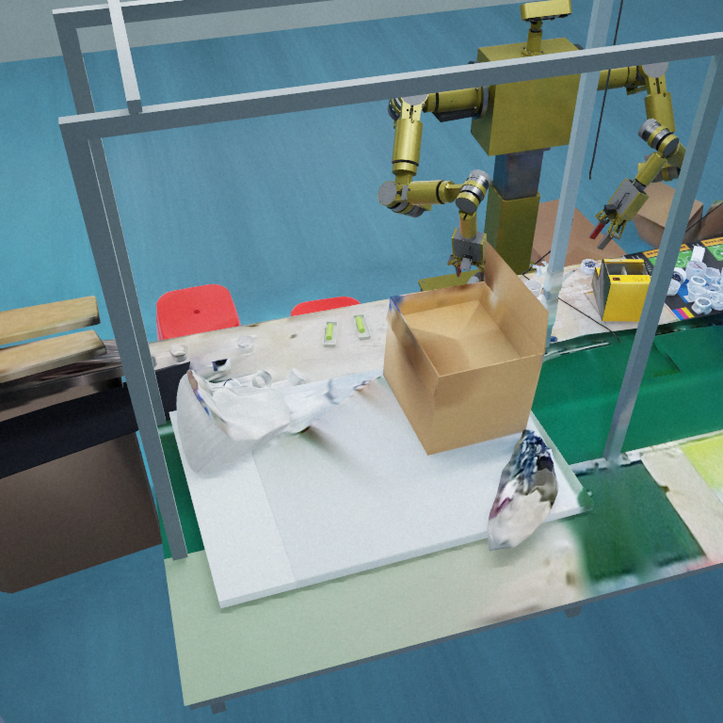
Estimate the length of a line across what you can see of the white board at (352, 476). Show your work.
Physical size ≈ 89.4 cm
Edge pixels: (195, 510), (548, 436)
Apparent size = √((548 - 195)² + (510 - 436)²) = 361 px
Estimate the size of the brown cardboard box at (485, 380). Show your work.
Physical size ≈ 42.7 cm
Edge pixels: (435, 289), (515, 433)
Apparent size = √((515 - 435)² + (433 - 289)²) = 165 px
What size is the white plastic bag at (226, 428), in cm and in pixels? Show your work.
Physical size ≈ 24.0 cm
Edge pixels: (177, 418), (270, 438)
Apparent size = √((270 - 177)² + (438 - 418)²) = 95 px
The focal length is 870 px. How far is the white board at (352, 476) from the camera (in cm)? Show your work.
Distance from the camera = focal length · physical size / apparent size = 870 · 89.4 / 361 = 215.5 cm
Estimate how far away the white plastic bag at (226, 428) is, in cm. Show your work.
Distance from the camera = focal length · physical size / apparent size = 870 · 24.0 / 95 = 219.8 cm
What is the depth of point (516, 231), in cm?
303.3
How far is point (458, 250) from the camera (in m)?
2.499
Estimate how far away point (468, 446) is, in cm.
220.0
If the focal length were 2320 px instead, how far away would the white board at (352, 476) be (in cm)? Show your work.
Distance from the camera = focal length · physical size / apparent size = 2320 · 89.4 / 361 = 574.5 cm
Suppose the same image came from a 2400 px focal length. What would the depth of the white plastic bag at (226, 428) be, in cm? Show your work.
Distance from the camera = focal length · physical size / apparent size = 2400 · 24.0 / 95 = 606.3 cm
